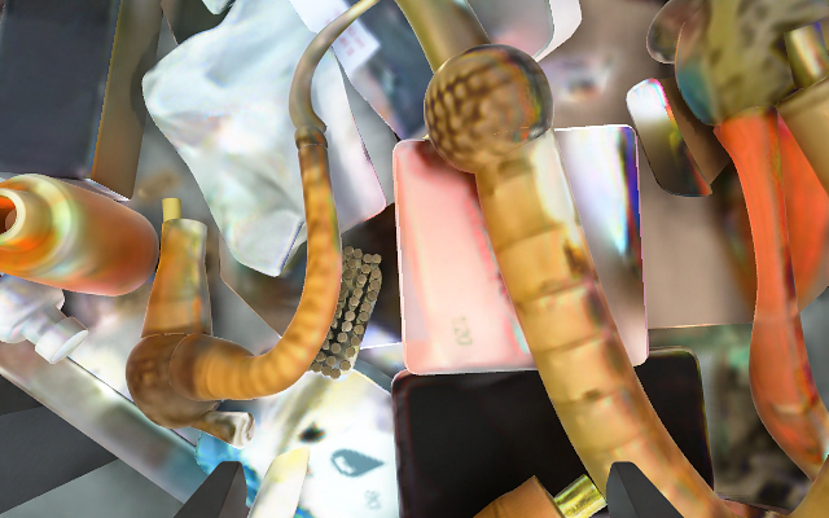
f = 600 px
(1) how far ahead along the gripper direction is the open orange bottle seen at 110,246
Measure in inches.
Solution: The open orange bottle seen at 110,246 is 5.6 in ahead.
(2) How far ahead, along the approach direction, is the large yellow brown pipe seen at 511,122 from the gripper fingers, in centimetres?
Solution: That'd be 14.7 cm.
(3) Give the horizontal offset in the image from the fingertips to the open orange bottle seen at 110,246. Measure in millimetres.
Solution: Around 135 mm left.
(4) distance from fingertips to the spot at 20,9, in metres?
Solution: roughly 0.293 m
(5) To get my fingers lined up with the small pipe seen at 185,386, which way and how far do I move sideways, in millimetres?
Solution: From here, 105 mm left.
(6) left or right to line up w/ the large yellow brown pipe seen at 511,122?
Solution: It's right for the large yellow brown pipe seen at 511,122.
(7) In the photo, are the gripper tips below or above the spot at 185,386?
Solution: In the photo, the gripper tips are below the spot at 185,386.
